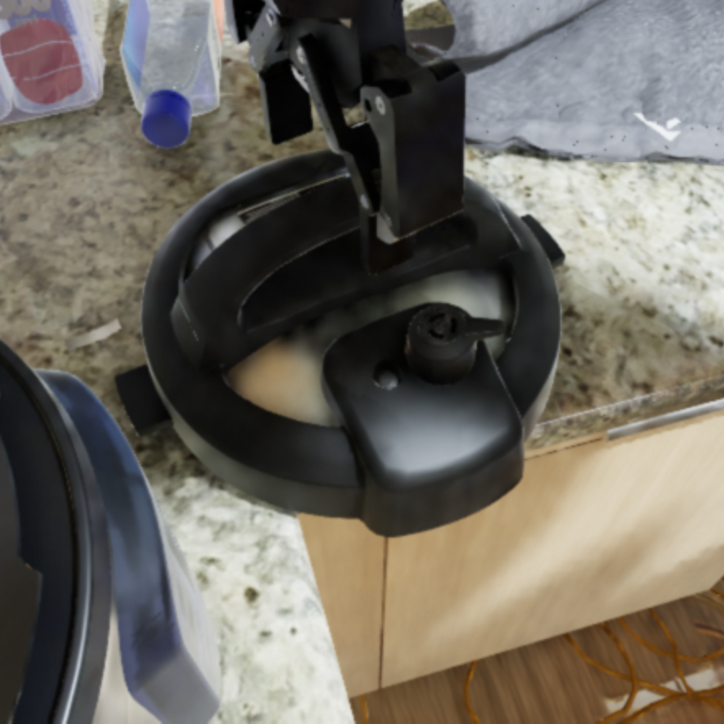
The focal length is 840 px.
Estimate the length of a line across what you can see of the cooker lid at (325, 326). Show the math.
True size ≈ 21.5 cm
Edges: (147, 272), (548, 395)
Size in pixels = √((548 - 147)² + (395 - 272)²) = 419 px
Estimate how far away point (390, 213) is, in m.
0.29
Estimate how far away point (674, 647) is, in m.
1.16
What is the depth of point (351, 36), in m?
0.27
